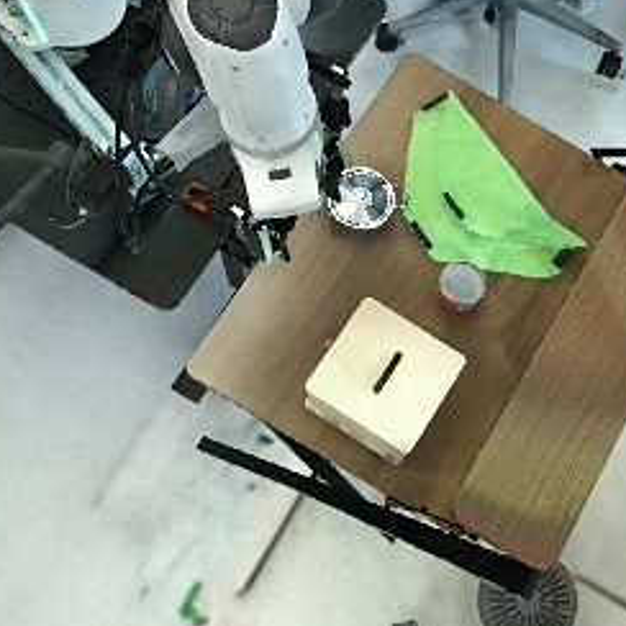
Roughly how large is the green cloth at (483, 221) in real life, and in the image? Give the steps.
Actual size ≈ 28.4 cm
Opposite edges: (410, 139), (531, 276)
Apparent size = √((531 − 410)² + (276 − 139)²) = 183 px
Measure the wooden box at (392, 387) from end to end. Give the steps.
Actual size ≈ 17.5 cm
Opposite edges: (324, 343), (433, 413)
Apparent size = √((433 − 324)² + (413 − 343)²) = 130 px
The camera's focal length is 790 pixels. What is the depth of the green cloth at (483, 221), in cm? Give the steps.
Depth = focal length × actual size / apparent size = 790 × 28.4 / 183 = 122.6 cm
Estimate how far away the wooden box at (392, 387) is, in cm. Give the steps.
Depth = focal length × actual size / apparent size = 790 × 17.5 / 130 = 106.3 cm
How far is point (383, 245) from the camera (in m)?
1.170
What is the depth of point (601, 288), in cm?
105.7
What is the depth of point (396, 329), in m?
1.022
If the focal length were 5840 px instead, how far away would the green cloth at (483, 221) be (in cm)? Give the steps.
Depth = focal length × actual size / apparent size = 5840 × 28.4 / 183 = 906.3 cm
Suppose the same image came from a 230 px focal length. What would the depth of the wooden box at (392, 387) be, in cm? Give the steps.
Depth = focal length × actual size / apparent size = 230 × 17.5 / 130 = 31.0 cm
